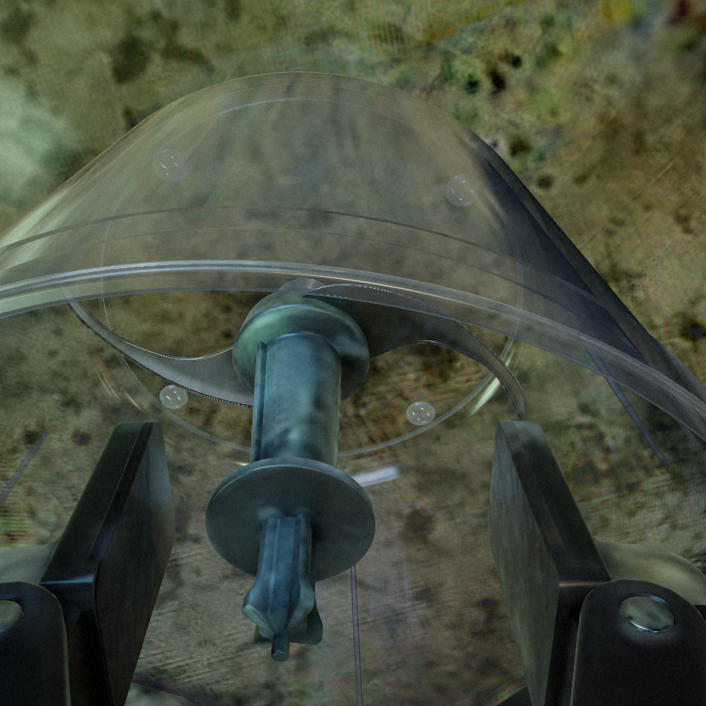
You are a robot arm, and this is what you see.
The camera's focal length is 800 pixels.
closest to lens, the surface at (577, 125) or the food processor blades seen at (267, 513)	food processor blades seen at (267, 513)
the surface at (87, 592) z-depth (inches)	3.4
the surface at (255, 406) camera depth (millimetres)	147
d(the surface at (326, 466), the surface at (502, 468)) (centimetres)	2.7
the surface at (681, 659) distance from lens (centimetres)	7.4
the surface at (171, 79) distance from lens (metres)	0.159
